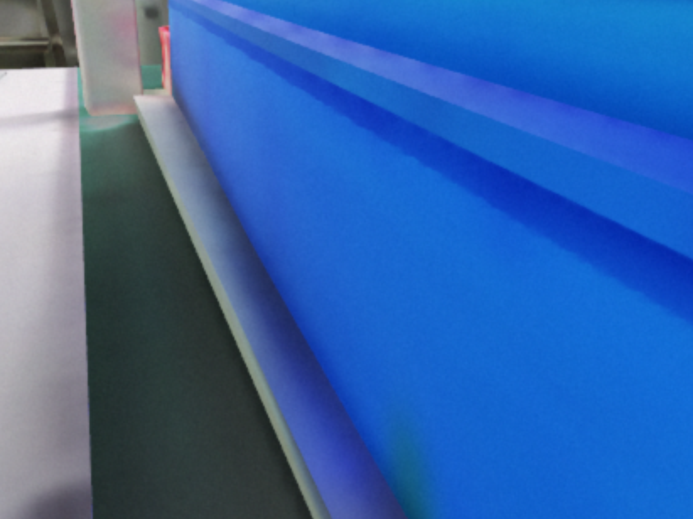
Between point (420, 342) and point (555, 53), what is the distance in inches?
2.10

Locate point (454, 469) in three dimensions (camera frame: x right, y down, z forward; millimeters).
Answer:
(17, 33, 93)

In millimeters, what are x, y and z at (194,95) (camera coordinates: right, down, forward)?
(-92, -100, 328)

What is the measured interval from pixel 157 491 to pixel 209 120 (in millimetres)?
195

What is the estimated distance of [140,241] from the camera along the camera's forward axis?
10.24 inches

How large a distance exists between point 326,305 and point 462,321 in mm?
61

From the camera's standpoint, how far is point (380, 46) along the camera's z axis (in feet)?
0.33

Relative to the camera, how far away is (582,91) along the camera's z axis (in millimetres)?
60

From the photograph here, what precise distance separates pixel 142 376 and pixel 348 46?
122mm

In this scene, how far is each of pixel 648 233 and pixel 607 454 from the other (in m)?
0.03

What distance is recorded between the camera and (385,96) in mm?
76

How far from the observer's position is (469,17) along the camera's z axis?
76 millimetres

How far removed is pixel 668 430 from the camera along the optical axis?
5.6 cm

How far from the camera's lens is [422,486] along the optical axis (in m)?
0.10

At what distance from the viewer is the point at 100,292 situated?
21.9 cm

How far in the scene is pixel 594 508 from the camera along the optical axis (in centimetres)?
6.6

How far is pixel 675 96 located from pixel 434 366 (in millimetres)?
57

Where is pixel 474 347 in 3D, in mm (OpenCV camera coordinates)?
(18, 12, 84)
